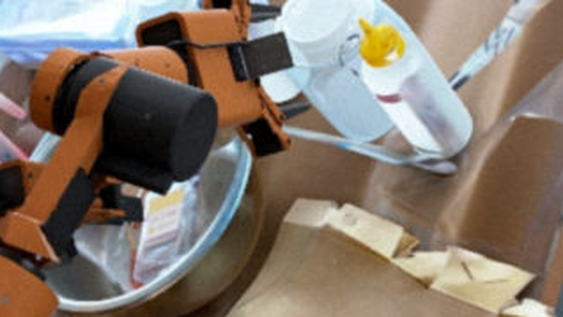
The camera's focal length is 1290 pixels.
Could you estimate how much farther the surface at (351, 224) is from the camera than the surface at (199, 80) (millimeters)?

249 millimeters

Could you estimate how much farther the surface at (0, 137) is from the camera than the steel ladle located at (434, 167) (millimeters)?

177 millimeters

How far off is the surface at (239, 4) from whoever took this picture (millimeters)?

960 millimeters

How far is the squeeze bottle located at (422, 89) from me, looking through this camera (millimeters)?

1035 millimeters

camera to the surface at (553, 213) distance pls
In millimeters, please.

1031 millimeters

Any idea how far the surface at (239, 4) is from the steel ladle located at (434, 167) (millimeters)?

244 millimeters

What's the z-distance of the surface at (195, 280) from the camera (millimeters)?

1089 millimeters

Using depth, how far is the squeeze bottle located at (422, 89) from the surface at (351, 224) (millimeters)?

146 millimeters

